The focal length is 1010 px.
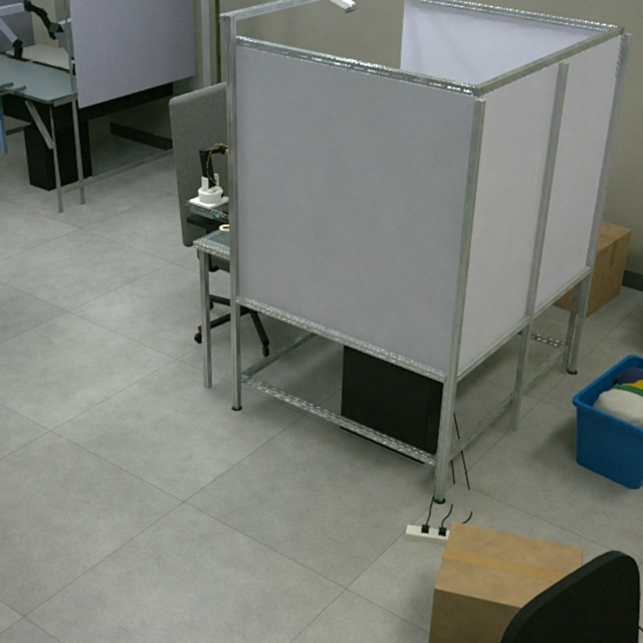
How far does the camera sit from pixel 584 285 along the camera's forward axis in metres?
4.811

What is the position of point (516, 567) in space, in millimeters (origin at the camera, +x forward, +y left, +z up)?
(3355, -646, -812)

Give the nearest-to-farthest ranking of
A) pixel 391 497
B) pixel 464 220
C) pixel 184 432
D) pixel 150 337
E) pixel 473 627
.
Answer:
pixel 473 627 → pixel 464 220 → pixel 391 497 → pixel 184 432 → pixel 150 337

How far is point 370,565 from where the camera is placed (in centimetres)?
378.4

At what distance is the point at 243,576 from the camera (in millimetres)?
3715

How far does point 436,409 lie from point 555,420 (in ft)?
2.390

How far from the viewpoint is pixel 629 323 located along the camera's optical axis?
5524mm

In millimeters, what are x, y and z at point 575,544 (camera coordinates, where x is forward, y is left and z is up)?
(3918, -979, -859)

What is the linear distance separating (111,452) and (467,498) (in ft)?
5.005

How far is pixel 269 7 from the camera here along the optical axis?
4.037 m

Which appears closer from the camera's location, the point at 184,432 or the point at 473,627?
the point at 473,627

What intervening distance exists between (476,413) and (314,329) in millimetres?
997

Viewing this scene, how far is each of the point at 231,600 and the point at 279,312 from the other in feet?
4.035

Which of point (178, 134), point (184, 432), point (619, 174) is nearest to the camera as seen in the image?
point (184, 432)

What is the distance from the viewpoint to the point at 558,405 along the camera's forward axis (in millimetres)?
4780

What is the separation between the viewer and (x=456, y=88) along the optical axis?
340.5 centimetres

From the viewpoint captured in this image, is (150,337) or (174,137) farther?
(150,337)

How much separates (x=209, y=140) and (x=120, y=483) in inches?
71.14

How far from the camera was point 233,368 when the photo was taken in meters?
4.575

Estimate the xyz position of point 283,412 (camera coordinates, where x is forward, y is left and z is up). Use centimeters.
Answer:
(466.8, 17.3, -41.8)

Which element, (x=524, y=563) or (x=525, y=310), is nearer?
(x=524, y=563)

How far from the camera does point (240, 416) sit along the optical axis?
463.0cm

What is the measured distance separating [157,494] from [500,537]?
4.689 ft
